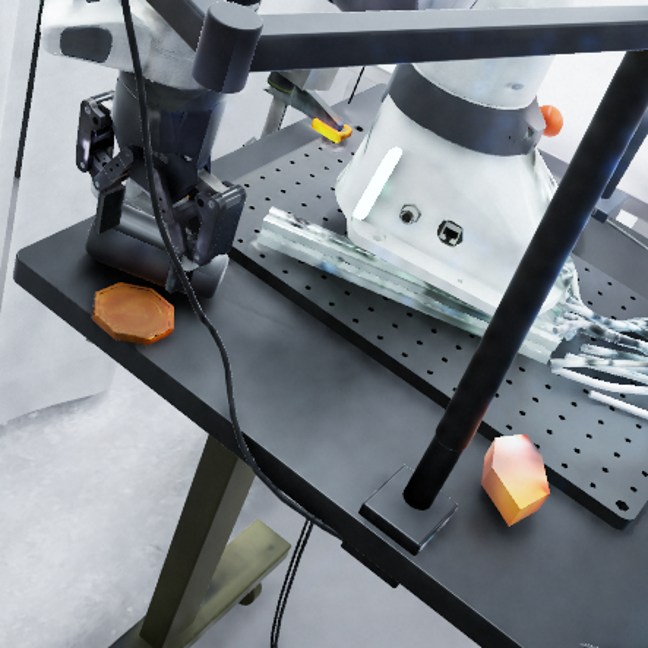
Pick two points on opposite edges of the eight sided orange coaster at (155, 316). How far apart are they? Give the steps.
True span: about 6.4 cm
Edges: (93, 305), (173, 321)
Apparent span = sqrt((173 - 93)^2 + (321 - 305)^2) = 82 px
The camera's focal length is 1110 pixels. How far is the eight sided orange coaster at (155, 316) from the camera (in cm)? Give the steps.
Depth = focal length * true span / apparent span = 1110 * 6.4 / 82 = 86.6 cm
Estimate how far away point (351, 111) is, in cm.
123.4
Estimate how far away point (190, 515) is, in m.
1.362
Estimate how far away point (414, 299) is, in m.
0.959
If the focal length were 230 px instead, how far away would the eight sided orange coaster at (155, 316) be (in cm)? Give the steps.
Depth = focal length * true span / apparent span = 230 * 6.4 / 82 = 18.0 cm
